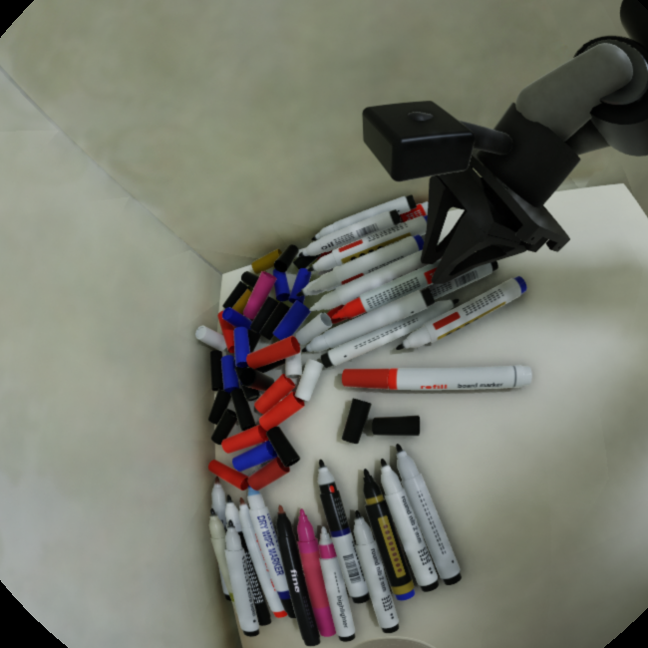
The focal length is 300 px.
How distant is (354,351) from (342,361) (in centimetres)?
1.4

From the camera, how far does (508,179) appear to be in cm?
13.4

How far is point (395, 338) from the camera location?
0.25 m

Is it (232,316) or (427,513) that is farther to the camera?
(232,316)

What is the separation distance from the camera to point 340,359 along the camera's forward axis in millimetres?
258

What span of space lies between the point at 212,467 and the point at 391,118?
31.2 centimetres

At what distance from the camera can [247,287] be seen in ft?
1.08

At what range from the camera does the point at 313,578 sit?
188mm

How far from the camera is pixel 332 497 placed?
0.21 meters

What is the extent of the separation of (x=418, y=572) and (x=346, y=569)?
0.06 meters

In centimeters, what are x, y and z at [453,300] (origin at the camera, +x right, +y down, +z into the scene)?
(11.3, -2.0, 24.3)

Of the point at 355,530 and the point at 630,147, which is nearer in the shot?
the point at 630,147

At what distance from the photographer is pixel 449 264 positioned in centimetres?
19.5

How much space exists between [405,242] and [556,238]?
0.447 feet

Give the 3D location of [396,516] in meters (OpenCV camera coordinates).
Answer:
(0.054, 0.149, 0.191)

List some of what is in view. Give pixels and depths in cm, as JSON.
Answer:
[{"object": "white marker", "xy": [469, 379], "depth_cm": 20.8}]

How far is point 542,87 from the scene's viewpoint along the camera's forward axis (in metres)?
0.09

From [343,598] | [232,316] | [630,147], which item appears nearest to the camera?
[630,147]
